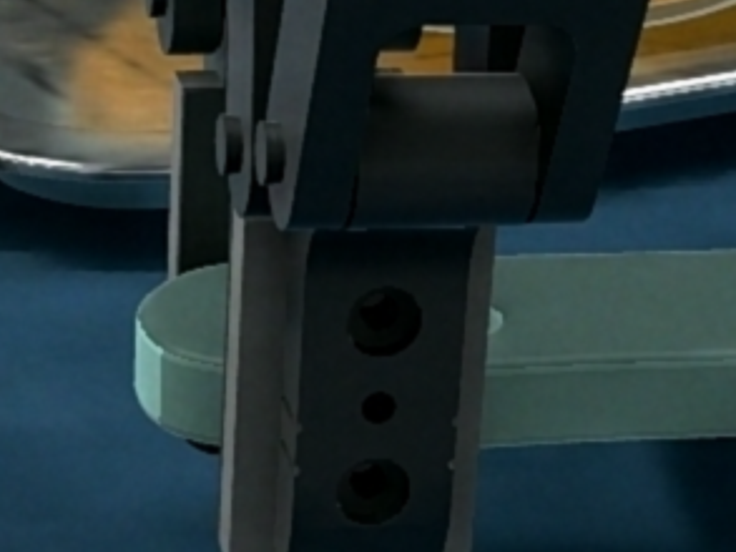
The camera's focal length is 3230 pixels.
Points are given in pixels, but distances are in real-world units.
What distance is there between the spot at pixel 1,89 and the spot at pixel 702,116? roughly 9.6 cm
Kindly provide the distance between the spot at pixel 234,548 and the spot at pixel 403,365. roughly 2.5 cm
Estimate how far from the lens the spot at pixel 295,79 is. roughly 24.3 cm
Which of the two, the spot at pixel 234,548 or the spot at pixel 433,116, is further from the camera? the spot at pixel 234,548
